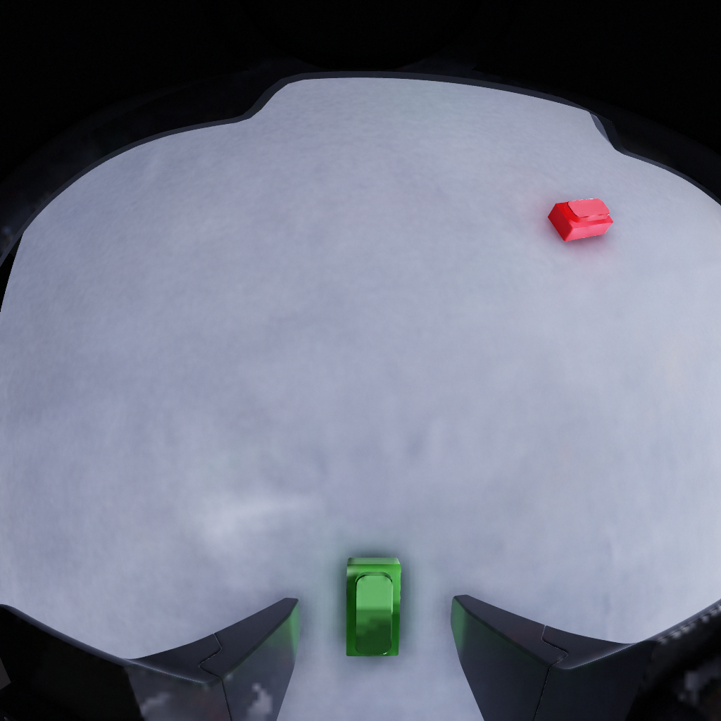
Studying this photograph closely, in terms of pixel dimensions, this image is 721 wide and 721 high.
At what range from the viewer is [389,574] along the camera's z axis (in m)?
0.094

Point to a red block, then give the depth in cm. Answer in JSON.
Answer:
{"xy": [577, 211], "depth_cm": 13.8}

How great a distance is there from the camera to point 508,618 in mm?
64

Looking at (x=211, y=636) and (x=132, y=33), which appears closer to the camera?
(x=132, y=33)

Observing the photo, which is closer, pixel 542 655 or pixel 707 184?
pixel 707 184

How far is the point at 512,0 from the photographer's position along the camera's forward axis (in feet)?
0.029

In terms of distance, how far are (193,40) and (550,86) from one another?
0.016 metres

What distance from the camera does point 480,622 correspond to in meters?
0.065

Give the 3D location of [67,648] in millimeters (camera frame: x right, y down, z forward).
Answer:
(-34, 33, 23)

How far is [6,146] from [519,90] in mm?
24

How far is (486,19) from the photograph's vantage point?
1.0 centimetres

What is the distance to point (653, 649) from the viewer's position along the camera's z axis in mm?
23

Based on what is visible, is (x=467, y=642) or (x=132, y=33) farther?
(x=467, y=642)

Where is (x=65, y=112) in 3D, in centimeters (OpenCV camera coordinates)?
(-1.4, -1.2, 1.1)

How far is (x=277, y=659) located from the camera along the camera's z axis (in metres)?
0.061

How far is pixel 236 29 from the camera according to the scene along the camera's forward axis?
0.010 meters

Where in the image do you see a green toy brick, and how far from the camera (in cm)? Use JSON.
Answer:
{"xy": [363, 627], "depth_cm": 8.5}
